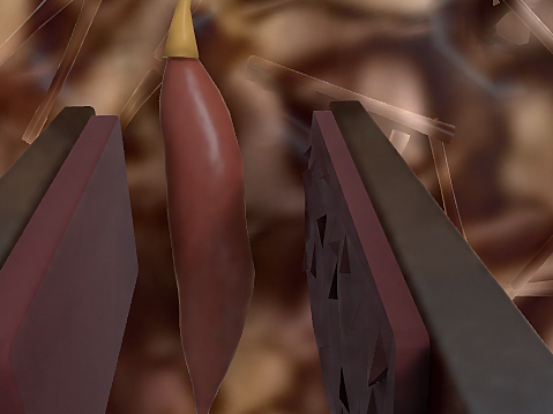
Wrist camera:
[request] The spot at [376, 17]: nearer than 14mm to the end effector's fingertips?
[reply] No
